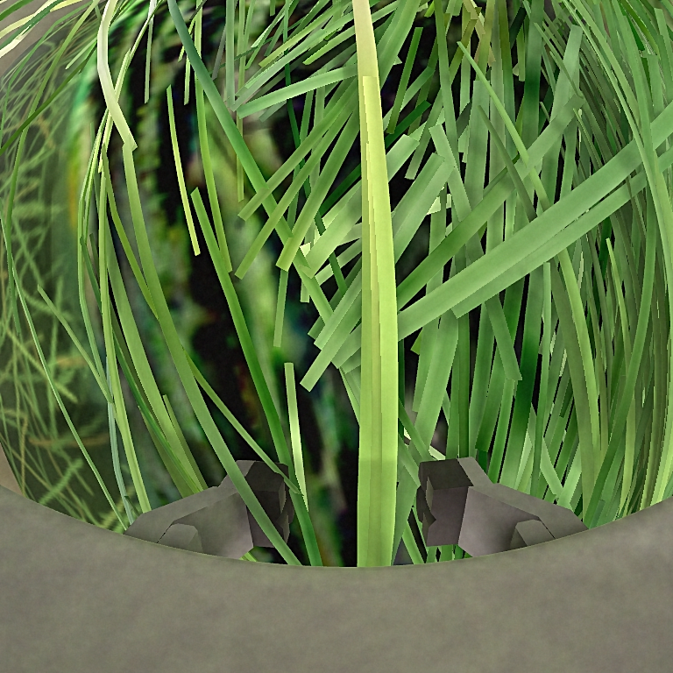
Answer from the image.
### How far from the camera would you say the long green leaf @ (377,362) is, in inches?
It's about 3.2 inches away.

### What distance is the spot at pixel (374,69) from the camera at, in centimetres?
7.1 centimetres.

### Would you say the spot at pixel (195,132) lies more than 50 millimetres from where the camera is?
Yes

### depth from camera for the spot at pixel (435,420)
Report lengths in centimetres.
8.6 centimetres or so.

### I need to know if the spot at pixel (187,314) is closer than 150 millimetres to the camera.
Yes

